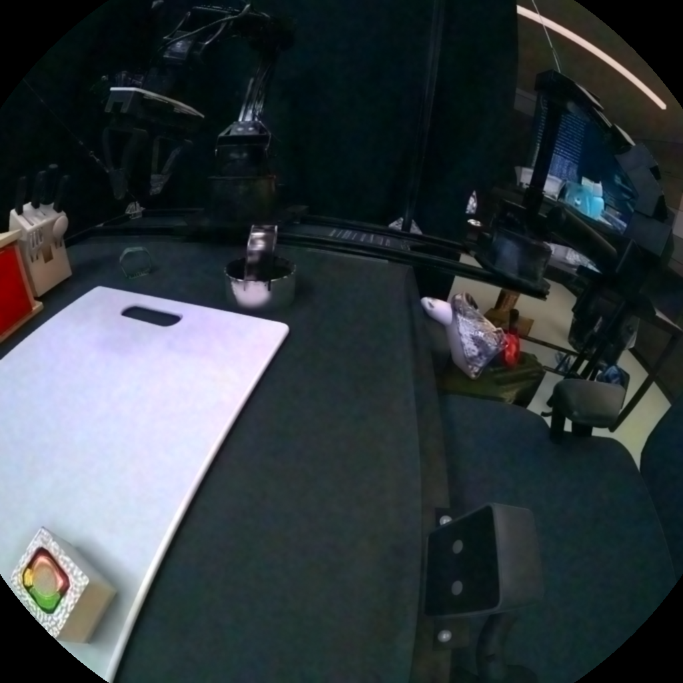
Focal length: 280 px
camera depth of the metal container at <269, 291> = 251 mm
the point at <161, 210> or the point at <158, 431> in front = the point at <158, 431>
the point at <69, 353>/the point at <170, 521> farther from lens = the point at <69, 353>
the metal container at <269, 291> distance from the point at <158, 431> = 156 mm
the point at <170, 521> → the point at <161, 210> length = 779 mm
lens-to-point at <327, 237> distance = 438 mm
measured depth of the point at <238, 47> = 377 mm
